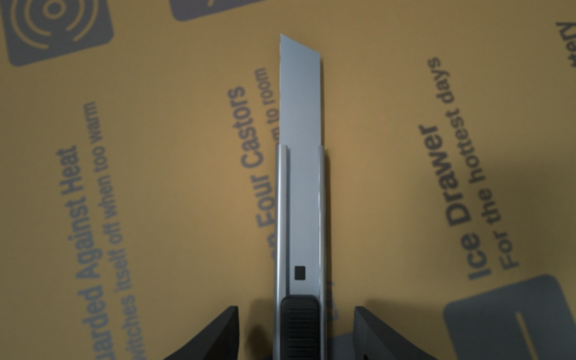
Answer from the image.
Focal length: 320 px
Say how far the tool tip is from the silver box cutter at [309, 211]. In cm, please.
3.8 cm
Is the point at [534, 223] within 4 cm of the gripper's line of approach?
no
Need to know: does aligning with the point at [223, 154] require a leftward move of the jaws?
yes
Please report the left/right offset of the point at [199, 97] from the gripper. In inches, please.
left by 1.5 in
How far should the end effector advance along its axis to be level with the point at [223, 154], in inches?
1.3 in
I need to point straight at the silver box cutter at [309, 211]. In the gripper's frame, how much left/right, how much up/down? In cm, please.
right by 0.5 cm, up by 3.2 cm
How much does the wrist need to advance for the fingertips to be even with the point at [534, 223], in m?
0.021 m
